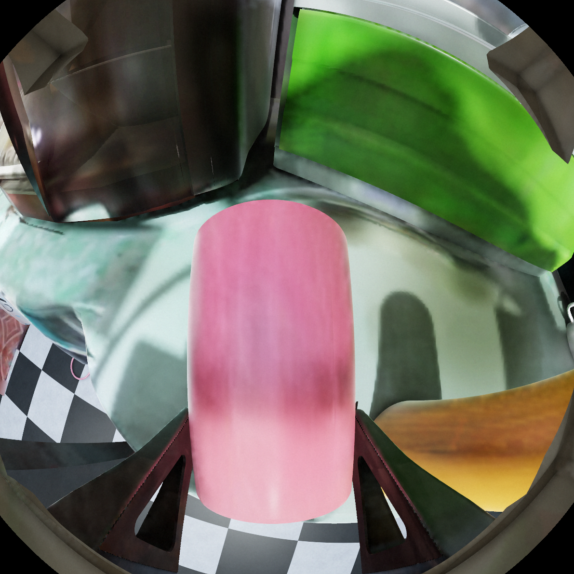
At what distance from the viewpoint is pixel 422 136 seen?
0.170 meters

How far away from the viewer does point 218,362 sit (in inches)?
2.72

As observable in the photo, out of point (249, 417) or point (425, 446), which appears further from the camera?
point (425, 446)

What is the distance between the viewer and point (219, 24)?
3.50 inches

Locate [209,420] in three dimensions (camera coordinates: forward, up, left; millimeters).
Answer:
(64, -40, 23)

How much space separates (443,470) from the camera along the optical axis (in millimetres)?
72

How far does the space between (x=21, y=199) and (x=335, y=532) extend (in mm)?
1275

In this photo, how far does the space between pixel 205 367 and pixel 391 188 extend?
0.239m

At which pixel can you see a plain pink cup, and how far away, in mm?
[301, 379], 66 mm

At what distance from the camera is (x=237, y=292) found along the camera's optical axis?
76mm

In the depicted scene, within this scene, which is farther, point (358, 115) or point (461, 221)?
point (461, 221)

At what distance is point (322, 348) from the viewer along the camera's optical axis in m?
0.073

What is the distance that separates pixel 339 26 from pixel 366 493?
0.282 meters

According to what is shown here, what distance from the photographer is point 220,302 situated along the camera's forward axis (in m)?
0.076

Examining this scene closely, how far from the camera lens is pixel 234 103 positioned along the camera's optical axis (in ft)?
0.488

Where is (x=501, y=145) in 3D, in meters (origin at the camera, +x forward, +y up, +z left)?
(0.135, 0.124, -0.189)

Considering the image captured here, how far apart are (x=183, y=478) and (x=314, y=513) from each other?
0.165 feet

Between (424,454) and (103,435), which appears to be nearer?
(424,454)
